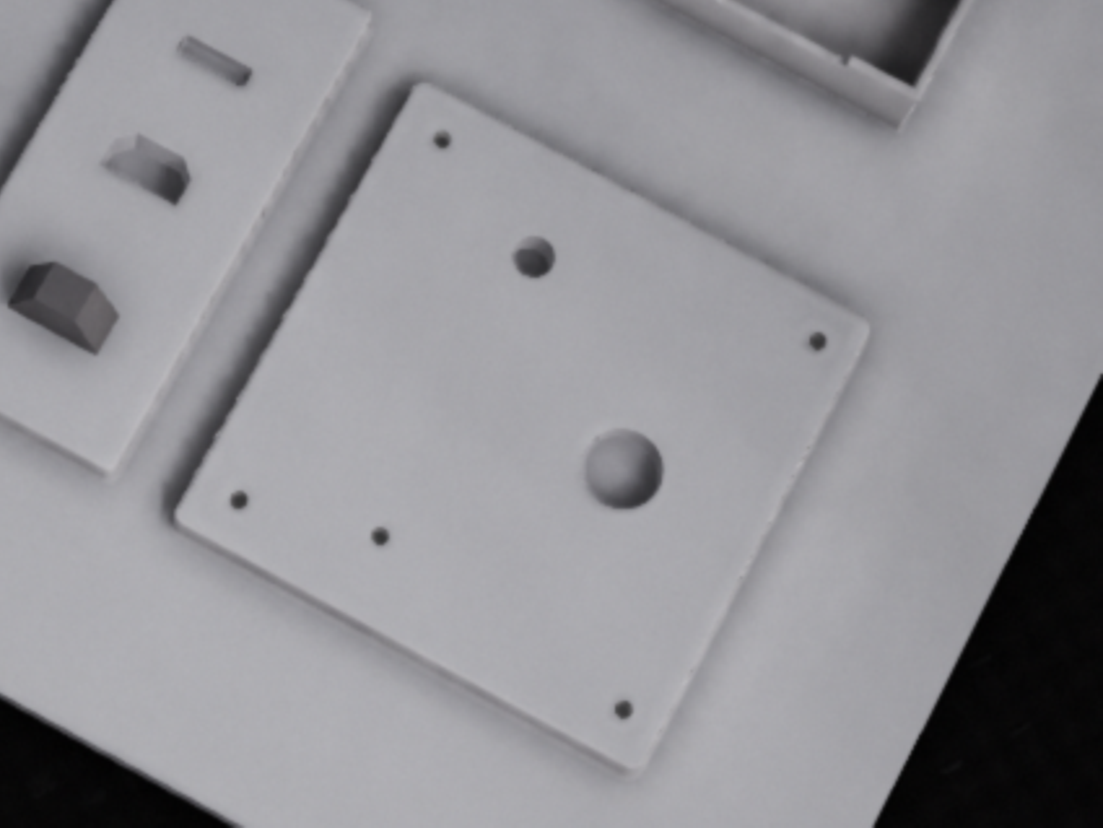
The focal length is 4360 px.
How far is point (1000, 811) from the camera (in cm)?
91.3
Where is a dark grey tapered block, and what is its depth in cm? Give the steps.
Pixel: (42, 289)
Edge pixels: (23, 279), (111, 328)
Apparent size = √((111 − 23)² + (328 − 279)²) = 101 px
Physical size ≈ 2.1 cm
Distance from the camera = focal length × physical size ÷ apparent size = 4360 × 2.1 ÷ 101 = 90.7 cm
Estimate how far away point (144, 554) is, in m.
0.907
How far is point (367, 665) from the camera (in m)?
0.904
